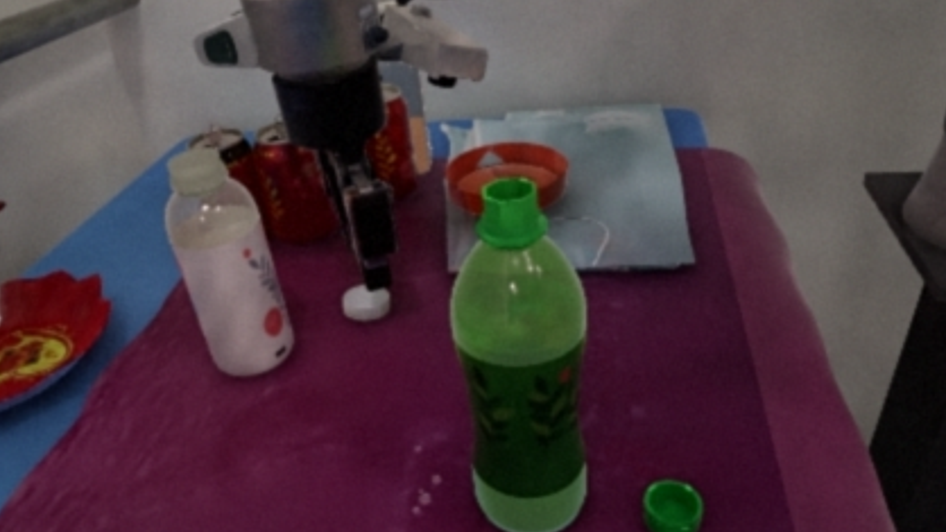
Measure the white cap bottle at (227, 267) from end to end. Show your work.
Physical size ≈ 17.3 cm
Edges: (188, 149), (262, 371)
Apparent size = √((262 − 188)² + (371 − 149)²) = 234 px
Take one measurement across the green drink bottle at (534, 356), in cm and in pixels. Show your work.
Physical size ≈ 6.0 cm
Edges: (457, 356), (583, 356)
Apparent size = 583 − 457 = 126 px
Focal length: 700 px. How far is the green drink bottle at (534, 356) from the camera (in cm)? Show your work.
Distance from the camera = focal length × physical size ÷ apparent size = 700 × 6.0 ÷ 126 = 33.3 cm
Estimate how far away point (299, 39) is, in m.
0.431
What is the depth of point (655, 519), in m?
0.374
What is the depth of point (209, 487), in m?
0.454
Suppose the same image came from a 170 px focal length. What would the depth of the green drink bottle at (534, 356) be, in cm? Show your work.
Distance from the camera = focal length × physical size ÷ apparent size = 170 × 6.0 ÷ 126 = 8.1 cm
